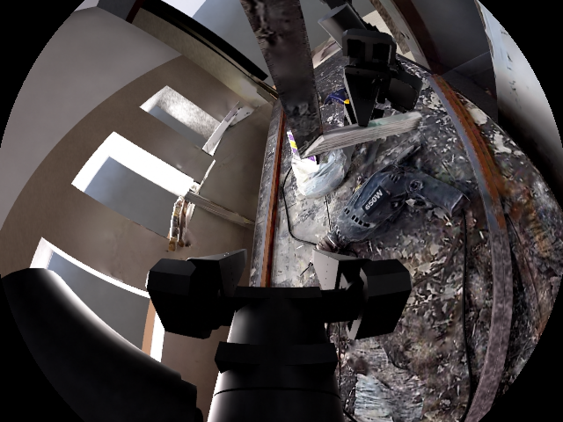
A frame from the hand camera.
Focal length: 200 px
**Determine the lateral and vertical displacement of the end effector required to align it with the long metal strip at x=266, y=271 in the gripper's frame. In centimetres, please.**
Move 3.7 cm to the left and 19.7 cm down.

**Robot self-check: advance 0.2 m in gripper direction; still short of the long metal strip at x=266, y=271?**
Yes

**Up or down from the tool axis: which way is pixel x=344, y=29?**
To aim directly at pixel x=344, y=29, the end effector must shift, in its own frame, up.

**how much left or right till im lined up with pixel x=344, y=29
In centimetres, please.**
For pixel x=344, y=29: 9.3 cm to the right.

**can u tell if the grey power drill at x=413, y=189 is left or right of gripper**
Right, no doubt.

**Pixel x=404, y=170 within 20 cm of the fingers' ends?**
No

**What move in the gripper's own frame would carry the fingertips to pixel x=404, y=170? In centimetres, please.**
In the end effector's own frame, reaching pixel x=404, y=170 takes a move of 22.3 cm to the right, 8.4 cm up and 12.8 cm forward.

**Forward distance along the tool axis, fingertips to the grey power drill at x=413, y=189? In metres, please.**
0.097 m ahead.

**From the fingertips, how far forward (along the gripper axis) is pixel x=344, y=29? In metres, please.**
Around 0.070 m forward.

